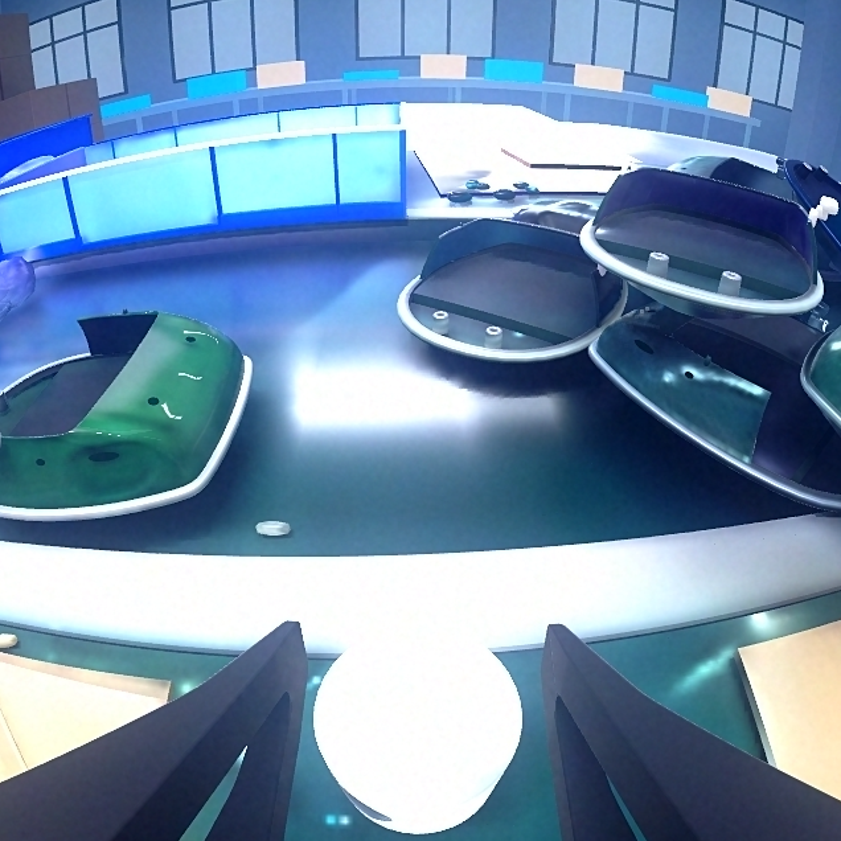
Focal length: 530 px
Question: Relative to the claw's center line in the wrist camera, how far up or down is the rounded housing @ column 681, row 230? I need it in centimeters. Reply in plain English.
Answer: To line the gripper up with the rounded housing @ column 681, row 230 in its own frame, it must move 8.5 cm up.

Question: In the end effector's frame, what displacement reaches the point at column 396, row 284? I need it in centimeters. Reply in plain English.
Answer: In the tool frame, the point at column 396, row 284 is offset from the fingertips by 3.3 cm to the left, 3.1 cm up and 37.1 cm forward.

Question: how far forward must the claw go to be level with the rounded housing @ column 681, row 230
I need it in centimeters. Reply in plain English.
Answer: To be level with the rounded housing @ column 681, row 230, the gripper must still advance 24.1 cm.

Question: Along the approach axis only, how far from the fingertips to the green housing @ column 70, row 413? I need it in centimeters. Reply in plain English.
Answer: The fingertips would draw even with the green housing @ column 70, row 413 after a forward move of 15.2 cm.

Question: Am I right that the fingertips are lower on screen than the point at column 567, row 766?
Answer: No.

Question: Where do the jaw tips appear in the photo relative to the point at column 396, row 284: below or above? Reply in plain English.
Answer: In the photo, the jaw tips are below the point at column 396, row 284.

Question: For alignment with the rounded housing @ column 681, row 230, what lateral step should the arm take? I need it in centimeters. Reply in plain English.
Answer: The horizontal offset in the image from the tool tip to the rounded housing @ column 681, row 230 is 15.5 cm to the right.

